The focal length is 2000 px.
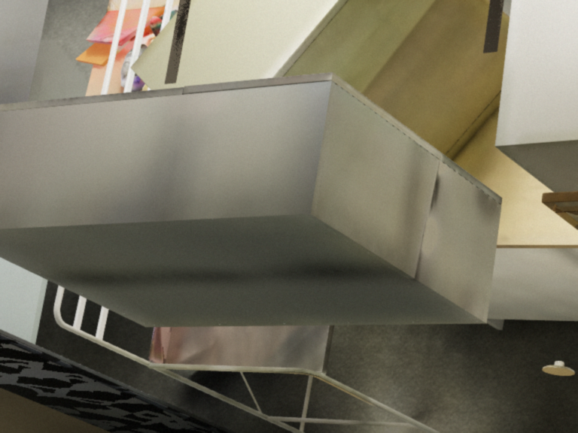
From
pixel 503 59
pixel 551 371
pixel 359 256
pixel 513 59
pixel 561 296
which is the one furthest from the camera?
pixel 561 296

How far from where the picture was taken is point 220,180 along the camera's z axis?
13.564 ft

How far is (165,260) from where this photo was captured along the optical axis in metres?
4.48

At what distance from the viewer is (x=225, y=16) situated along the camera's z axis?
192.52 inches

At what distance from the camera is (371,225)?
13.673 ft

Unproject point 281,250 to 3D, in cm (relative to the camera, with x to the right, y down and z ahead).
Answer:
(-1.5, 7.3, 425.8)

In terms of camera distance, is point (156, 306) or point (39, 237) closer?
point (39, 237)

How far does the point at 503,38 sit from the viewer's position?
5.15m

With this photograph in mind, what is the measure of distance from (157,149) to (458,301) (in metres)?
0.77

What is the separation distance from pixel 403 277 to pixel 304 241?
0.880 feet

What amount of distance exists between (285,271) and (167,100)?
0.46 meters

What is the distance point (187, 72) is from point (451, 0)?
26.67 inches

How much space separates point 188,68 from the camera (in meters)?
4.90

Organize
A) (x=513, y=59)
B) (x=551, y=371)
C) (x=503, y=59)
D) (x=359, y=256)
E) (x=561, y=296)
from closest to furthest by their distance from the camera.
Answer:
(x=359, y=256) → (x=513, y=59) → (x=551, y=371) → (x=503, y=59) → (x=561, y=296)

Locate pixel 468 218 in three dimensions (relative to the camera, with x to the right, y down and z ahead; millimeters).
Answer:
(406, 4, 4519)

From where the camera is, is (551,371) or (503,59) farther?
(503,59)

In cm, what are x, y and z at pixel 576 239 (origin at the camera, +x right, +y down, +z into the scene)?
(72.6, 5.8, 505.2)

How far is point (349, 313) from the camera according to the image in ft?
15.35

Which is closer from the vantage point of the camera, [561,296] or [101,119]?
[101,119]

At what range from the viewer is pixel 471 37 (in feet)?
16.64

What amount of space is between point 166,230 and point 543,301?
1795mm

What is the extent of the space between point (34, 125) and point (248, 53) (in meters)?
0.60

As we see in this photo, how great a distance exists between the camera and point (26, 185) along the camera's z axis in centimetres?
443.8
